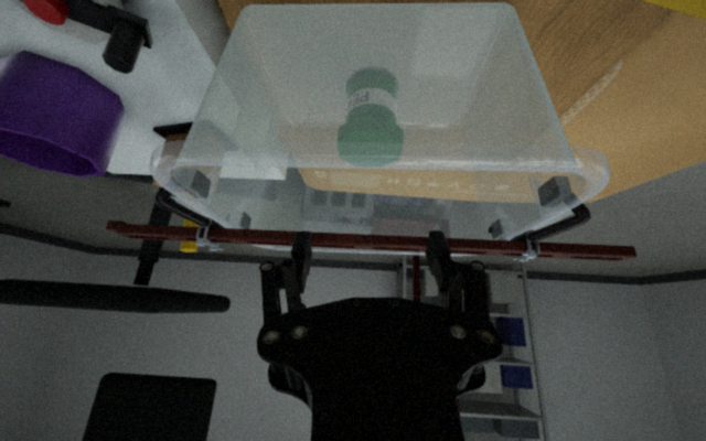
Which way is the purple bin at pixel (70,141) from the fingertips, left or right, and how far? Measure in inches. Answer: Left by 10.3 in
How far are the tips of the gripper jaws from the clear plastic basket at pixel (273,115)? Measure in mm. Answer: 95 mm
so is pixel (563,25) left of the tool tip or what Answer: No
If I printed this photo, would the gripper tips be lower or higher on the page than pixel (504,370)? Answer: Higher
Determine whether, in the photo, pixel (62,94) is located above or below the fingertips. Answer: Above
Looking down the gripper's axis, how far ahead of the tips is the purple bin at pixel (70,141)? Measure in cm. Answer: 11.6 cm
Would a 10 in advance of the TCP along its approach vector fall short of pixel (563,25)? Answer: No
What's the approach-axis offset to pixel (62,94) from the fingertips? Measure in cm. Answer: 13.7 cm
